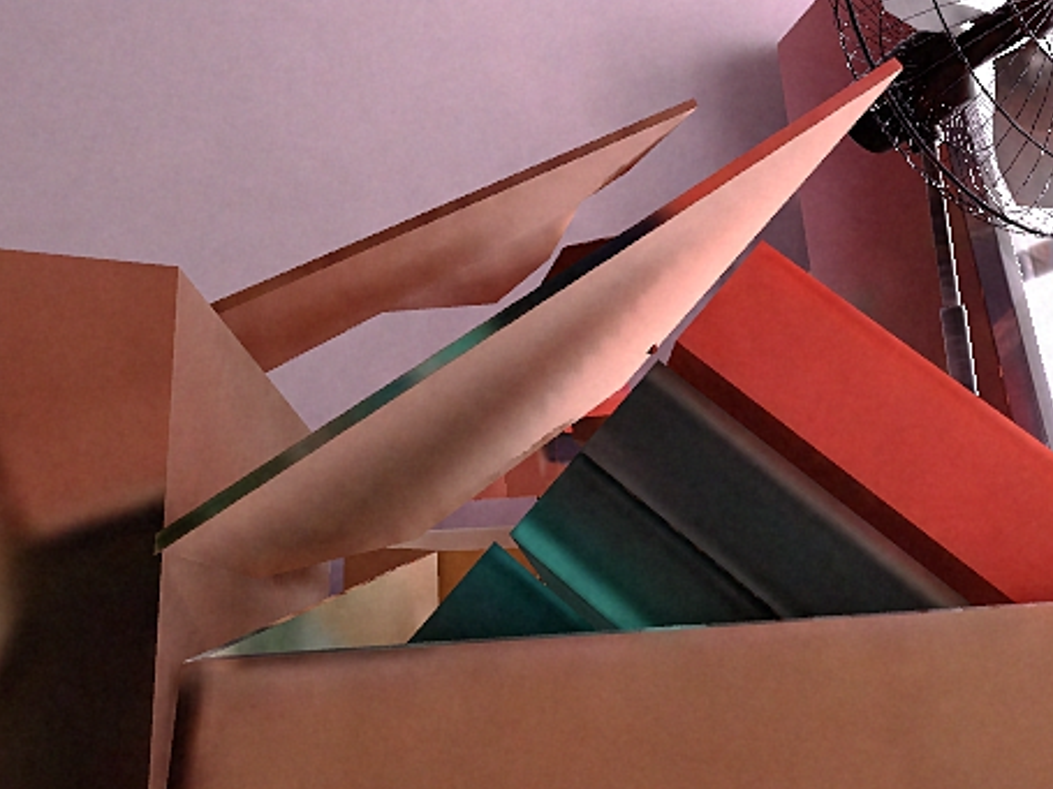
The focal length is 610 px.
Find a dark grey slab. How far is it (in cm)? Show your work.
Pixel: (797, 519)
Endpoints: (734, 580), (812, 480)
Apparent size = sqrt((812 - 734)^2 + (580 - 480)^2) = 127 px
Actual size ≈ 4.6 cm
Depth = focal length * actual size / apparent size = 610 * 4.6 / 127 = 22.1 cm
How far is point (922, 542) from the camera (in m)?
0.220
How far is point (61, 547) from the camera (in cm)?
16.0
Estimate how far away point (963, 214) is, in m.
1.371
